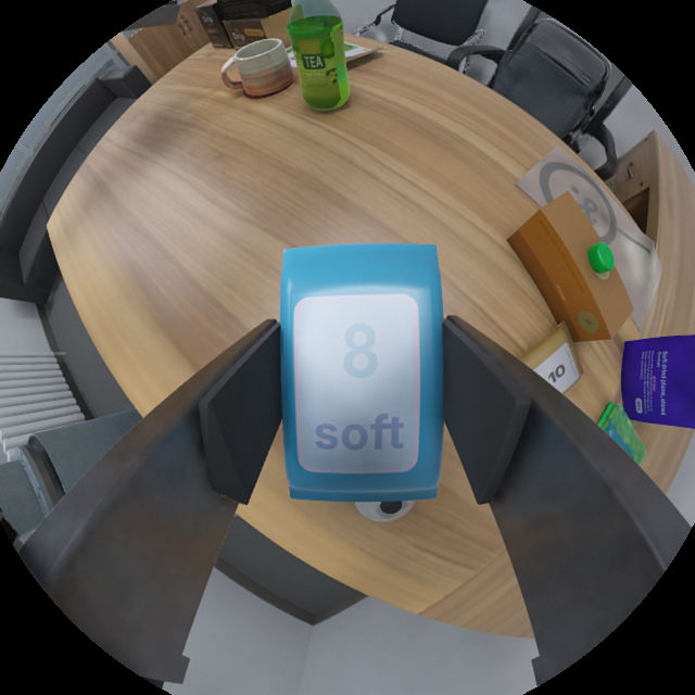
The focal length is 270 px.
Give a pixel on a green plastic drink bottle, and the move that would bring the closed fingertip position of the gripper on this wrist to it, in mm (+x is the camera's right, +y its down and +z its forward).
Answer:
(325, 74), offset (-32, -331, 109)

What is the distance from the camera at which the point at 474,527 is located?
251mm

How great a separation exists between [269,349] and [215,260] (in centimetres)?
25.9

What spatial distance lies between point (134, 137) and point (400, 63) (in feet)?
1.72

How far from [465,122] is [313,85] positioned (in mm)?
215

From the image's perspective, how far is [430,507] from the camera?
0.26 meters

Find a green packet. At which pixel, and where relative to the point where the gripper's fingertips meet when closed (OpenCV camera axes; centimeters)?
(627, 431), offset (38.1, 11.2, 12.0)

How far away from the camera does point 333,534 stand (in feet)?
0.85

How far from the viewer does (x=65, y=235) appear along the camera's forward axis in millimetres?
299

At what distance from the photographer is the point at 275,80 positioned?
249 mm

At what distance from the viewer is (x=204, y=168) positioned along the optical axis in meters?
0.28

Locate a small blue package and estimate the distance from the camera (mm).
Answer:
[371,440], 78 mm

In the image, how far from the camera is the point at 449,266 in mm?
259

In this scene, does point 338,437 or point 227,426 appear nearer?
point 227,426

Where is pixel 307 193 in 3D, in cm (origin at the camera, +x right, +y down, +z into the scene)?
(-4.5, -17.5, 26.9)

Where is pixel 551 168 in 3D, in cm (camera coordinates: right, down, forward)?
(29.9, -26.2, 25.0)

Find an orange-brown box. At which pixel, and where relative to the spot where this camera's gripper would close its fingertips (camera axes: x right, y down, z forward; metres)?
(594,318), offset (0.241, -0.032, 0.094)

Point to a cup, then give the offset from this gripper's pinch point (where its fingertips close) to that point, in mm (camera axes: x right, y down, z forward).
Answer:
(257, 58), offset (-129, -405, 107)

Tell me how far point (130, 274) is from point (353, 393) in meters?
0.39

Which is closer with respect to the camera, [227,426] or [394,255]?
[227,426]

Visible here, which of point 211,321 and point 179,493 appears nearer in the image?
point 179,493

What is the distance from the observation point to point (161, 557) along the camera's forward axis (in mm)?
23
